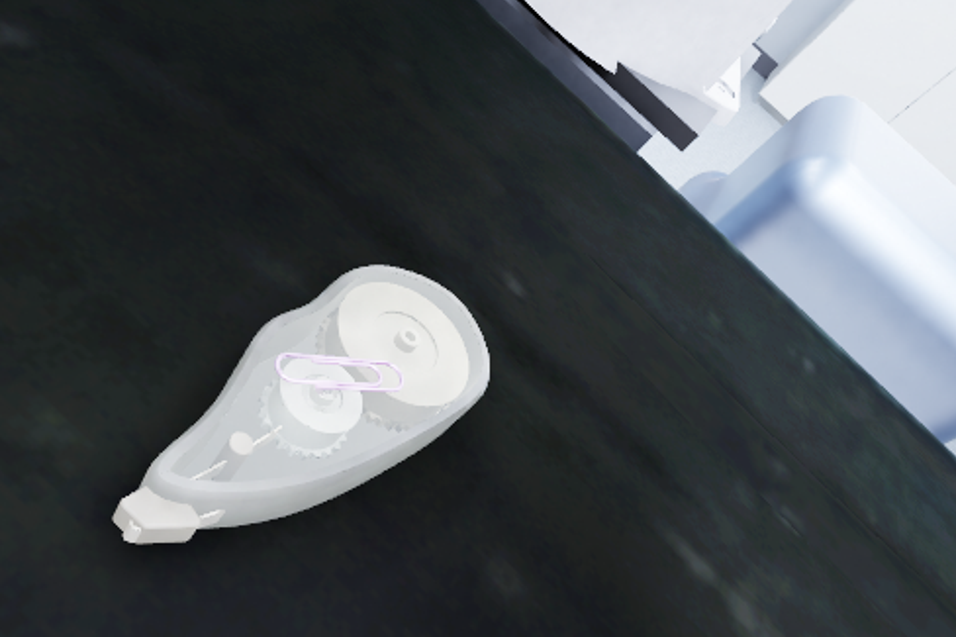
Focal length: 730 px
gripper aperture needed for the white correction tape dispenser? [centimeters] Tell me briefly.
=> The breadth of the white correction tape dispenser is about 3.1 cm.
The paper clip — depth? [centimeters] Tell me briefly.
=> The paper clip lies at roughly 13.8 cm from the camera.
